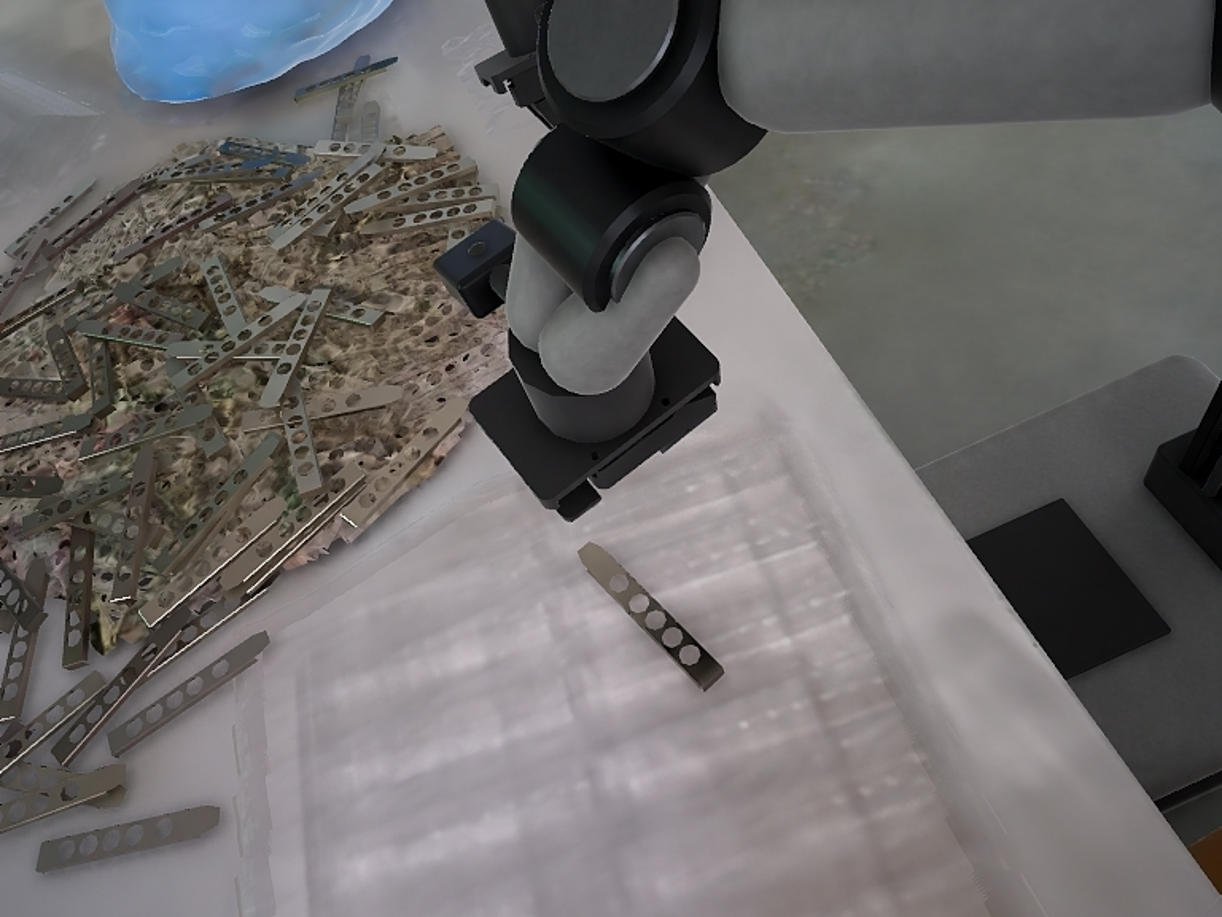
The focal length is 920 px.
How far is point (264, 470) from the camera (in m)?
0.677
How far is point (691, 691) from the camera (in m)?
0.518
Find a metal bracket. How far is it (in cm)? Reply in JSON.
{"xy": [70, 659], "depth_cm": 62.7}
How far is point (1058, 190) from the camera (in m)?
1.688
